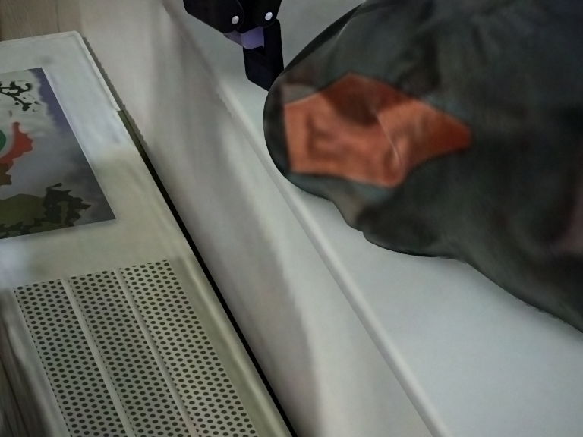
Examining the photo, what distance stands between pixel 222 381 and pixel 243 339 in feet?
0.140

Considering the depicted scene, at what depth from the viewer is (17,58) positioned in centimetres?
134.8

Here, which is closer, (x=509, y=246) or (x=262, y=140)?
(x=509, y=246)

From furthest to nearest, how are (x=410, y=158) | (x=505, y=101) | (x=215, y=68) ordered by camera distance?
1. (x=215, y=68)
2. (x=410, y=158)
3. (x=505, y=101)

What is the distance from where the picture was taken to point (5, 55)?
4.436 feet

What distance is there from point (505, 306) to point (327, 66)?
0.441 feet

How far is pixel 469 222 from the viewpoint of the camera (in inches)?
31.53

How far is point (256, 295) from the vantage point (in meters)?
1.054

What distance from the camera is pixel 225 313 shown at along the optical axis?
3.588ft

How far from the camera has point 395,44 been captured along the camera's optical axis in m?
0.815

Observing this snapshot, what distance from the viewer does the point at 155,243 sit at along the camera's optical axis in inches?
45.39

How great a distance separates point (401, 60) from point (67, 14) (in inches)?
26.17

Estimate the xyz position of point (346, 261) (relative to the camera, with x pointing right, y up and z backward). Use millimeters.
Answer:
(24, -18, -839)

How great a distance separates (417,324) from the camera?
2.627ft

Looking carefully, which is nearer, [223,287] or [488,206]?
[488,206]

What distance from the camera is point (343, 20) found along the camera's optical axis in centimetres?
88.2

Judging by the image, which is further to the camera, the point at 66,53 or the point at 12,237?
the point at 66,53

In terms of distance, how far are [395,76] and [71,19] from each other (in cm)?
64.9

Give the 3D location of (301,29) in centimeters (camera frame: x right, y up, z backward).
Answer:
(0.5, 9.8, -101.5)

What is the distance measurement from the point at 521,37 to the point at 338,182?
0.129m

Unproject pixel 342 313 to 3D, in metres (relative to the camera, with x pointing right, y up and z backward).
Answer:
(0.024, -0.044, -0.898)

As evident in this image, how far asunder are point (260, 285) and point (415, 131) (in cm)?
25.6

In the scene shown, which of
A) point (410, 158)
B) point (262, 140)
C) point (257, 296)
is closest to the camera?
point (410, 158)
